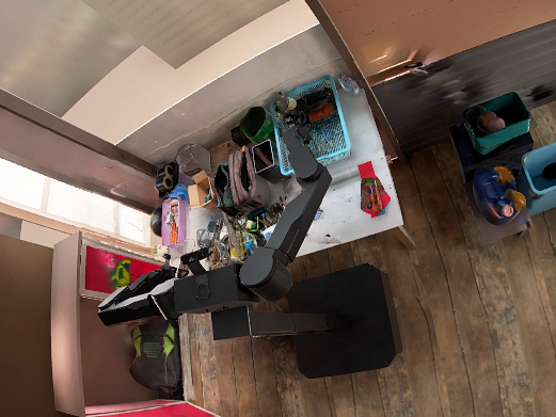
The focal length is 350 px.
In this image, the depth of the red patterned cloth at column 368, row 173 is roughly 1.4 m.
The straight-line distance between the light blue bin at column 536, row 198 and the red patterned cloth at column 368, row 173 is 1.0 m.
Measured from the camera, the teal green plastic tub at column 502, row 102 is 1.5 m away.
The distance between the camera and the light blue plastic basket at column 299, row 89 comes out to 1.5 m.
